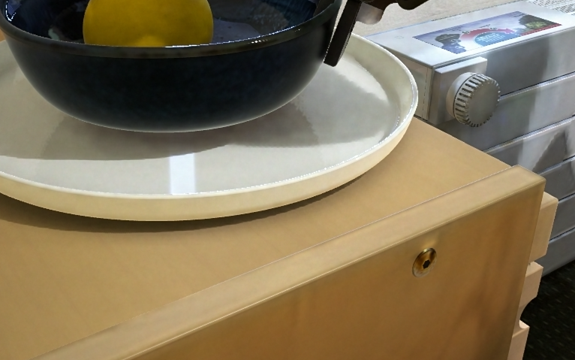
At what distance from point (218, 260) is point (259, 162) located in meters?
0.07

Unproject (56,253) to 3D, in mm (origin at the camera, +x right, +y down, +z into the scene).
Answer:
(-95, 30, 306)

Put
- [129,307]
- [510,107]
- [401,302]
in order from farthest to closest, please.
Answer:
1. [510,107]
2. [401,302]
3. [129,307]

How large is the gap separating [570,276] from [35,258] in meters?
1.37

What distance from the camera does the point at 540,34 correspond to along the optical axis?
0.94m

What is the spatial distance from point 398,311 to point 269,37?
0.445ft

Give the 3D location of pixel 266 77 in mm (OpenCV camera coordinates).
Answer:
(-10, -47, 344)

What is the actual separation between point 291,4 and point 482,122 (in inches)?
18.78

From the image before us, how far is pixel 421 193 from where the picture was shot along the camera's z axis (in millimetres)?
354

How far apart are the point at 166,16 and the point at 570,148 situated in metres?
0.86

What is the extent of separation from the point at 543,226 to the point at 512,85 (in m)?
0.60

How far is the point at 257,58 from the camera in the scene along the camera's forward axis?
1.094ft

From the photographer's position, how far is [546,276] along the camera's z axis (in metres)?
1.48

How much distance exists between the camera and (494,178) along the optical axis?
0.36 m

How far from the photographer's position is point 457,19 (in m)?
0.99

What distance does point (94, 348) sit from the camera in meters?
0.25

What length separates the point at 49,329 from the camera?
26.5 cm

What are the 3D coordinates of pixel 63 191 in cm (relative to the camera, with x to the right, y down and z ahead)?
(-9.3, 0.5, 30.8)

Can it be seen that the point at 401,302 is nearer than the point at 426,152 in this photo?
Yes

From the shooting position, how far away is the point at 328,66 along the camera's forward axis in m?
0.48

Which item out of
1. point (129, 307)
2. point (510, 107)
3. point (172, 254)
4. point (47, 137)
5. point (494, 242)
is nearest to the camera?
point (129, 307)

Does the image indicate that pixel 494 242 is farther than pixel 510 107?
No
